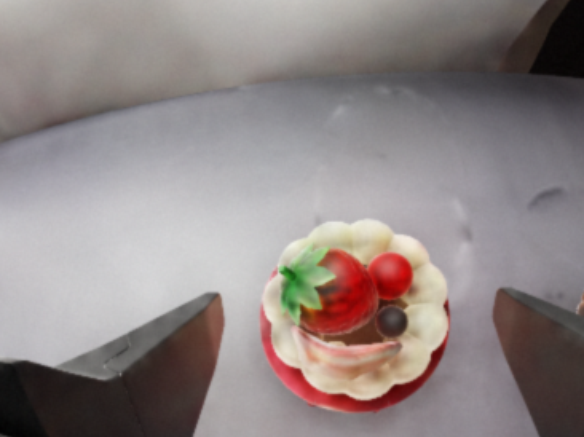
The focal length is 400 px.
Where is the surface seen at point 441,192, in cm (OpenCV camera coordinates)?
(7.0, -1.3, 18.2)

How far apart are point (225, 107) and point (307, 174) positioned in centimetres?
6.6

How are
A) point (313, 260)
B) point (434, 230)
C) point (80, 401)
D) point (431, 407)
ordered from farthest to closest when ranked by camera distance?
point (434, 230), point (431, 407), point (313, 260), point (80, 401)

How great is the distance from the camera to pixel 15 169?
0.219m

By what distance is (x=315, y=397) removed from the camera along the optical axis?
11.7 cm

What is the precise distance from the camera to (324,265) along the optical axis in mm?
101

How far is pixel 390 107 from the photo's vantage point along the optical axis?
0.682 ft

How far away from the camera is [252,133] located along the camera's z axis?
0.207 meters

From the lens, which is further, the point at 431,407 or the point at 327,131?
the point at 327,131

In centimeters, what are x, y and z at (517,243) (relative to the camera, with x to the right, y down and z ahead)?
(10.4, 1.0, 16.6)

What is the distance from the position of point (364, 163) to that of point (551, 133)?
0.114 metres

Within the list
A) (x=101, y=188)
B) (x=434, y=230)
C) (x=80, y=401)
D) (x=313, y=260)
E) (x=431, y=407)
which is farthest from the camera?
(x=101, y=188)

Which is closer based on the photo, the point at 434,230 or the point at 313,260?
the point at 313,260

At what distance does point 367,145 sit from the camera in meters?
0.197

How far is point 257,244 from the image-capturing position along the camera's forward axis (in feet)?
0.583

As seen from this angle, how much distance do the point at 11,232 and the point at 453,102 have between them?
0.263 meters

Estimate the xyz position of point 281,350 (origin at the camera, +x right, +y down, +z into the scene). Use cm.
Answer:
(-0.3, 3.8, 11.1)

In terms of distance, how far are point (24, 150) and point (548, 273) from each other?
1.016ft

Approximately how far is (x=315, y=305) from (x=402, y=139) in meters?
0.129

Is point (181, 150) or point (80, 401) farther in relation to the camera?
point (181, 150)

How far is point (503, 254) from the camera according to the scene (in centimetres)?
16.4

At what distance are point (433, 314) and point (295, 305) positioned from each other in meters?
0.042

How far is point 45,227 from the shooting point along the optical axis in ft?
0.640
